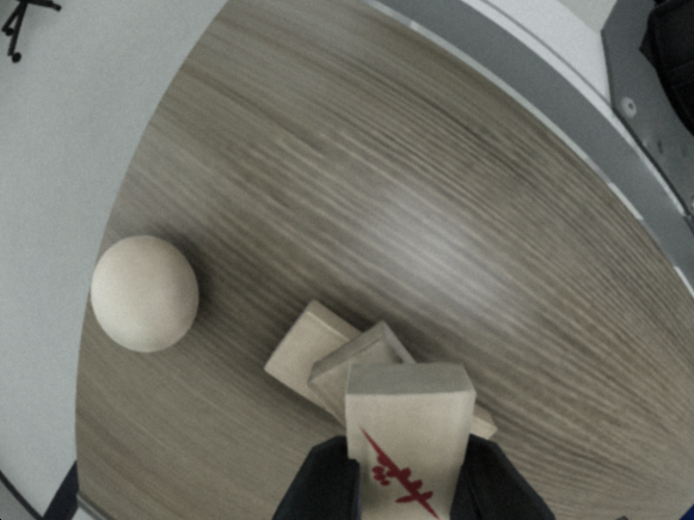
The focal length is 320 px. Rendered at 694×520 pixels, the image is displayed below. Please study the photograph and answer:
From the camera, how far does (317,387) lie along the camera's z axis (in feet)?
0.304

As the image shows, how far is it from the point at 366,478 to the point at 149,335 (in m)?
0.075

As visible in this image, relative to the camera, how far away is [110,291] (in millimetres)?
80

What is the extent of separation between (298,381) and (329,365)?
0.83 inches

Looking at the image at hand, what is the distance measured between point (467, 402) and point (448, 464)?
2.0 centimetres

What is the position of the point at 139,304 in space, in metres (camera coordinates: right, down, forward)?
(-0.063, 0.014, 0.083)

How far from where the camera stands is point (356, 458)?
6.8cm

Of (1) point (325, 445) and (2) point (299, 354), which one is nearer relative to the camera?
(1) point (325, 445)

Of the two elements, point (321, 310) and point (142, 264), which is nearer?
point (142, 264)

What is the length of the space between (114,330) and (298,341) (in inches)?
2.45

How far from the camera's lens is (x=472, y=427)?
109mm

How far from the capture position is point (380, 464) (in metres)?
0.068

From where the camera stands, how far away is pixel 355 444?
0.067 m

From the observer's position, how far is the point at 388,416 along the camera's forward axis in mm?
65

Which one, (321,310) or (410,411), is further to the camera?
(321,310)

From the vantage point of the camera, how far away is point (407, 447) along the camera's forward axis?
67mm

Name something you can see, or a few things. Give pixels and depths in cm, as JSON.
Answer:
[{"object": "cream ball", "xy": [160, 310], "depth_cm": 8.7}, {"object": "light wooden block", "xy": [409, 408], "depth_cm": 6.4}]

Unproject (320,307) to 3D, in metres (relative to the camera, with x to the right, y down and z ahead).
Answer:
(-0.009, 0.017, 0.114)
